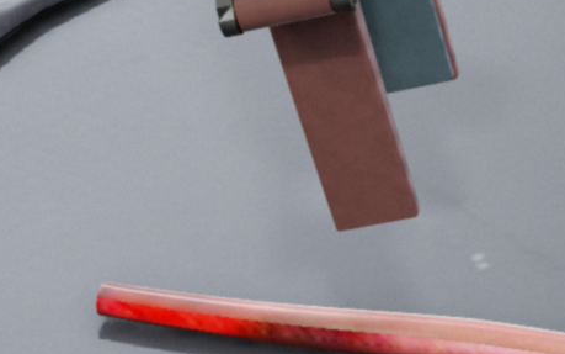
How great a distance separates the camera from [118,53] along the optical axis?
100.7cm

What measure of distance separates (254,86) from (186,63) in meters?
0.03

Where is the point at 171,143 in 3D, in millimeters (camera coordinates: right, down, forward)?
(-34, -10, 948)

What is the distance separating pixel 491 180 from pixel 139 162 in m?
0.11

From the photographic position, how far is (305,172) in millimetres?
933

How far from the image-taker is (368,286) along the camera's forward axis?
868mm

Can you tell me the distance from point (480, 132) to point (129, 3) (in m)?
0.15

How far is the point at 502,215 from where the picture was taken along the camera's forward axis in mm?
911

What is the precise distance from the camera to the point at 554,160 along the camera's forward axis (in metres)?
0.94

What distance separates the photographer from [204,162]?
937 millimetres

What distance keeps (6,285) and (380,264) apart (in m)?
0.11

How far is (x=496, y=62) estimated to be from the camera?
1011mm

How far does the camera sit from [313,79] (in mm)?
728

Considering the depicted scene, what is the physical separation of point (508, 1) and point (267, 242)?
20.3 centimetres

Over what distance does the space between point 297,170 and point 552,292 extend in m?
0.10

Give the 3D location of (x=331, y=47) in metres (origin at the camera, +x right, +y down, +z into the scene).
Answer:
(0.012, -0.031, 0.723)

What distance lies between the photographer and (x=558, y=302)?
863 millimetres

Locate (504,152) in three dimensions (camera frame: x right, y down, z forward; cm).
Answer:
(6.9, -0.8, 95.0)
